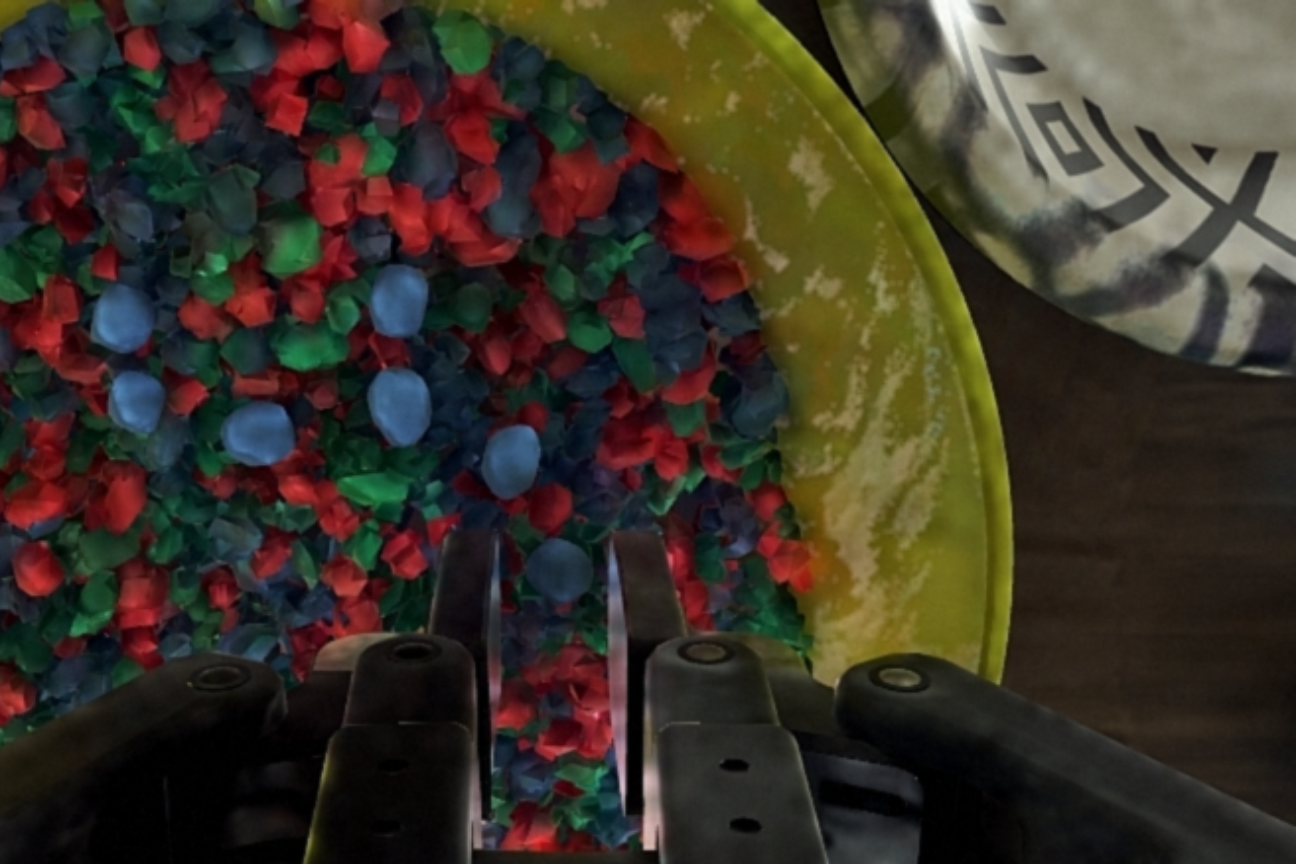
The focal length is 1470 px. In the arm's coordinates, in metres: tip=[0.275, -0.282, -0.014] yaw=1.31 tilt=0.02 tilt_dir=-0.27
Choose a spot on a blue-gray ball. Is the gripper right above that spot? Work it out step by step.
Blue-gray ball: pixel (555, 578)
Where the gripper would land: (553, 593)
Gap right in the picture ≈ 0.000 m
Gap up in the picture ≈ 0.002 m
Picture right, in the arm's axes = (cos(yaw), sin(yaw)) = (cos(1.31), sin(1.31)) = (0.258, 0.966)
Picture up, in the arm's axes = (-sin(yaw), cos(yaw)) = (-0.966, 0.258)
Move = gap right * picture right + gap up * picture up = 0.000 * (0.258, 0.966) + 0.002 * (-0.966, 0.258) = (-0.002, 0.001) m
Target = tip + move = (0.275, -0.282) + (-0.002, 0.001) = (0.273, -0.281) m
Distance to move = sqrt((-0.002)^2 + 0.001^2) = 0.002 m
Lined up (within 0.02 m)? 0.002 < 0.02, so yes
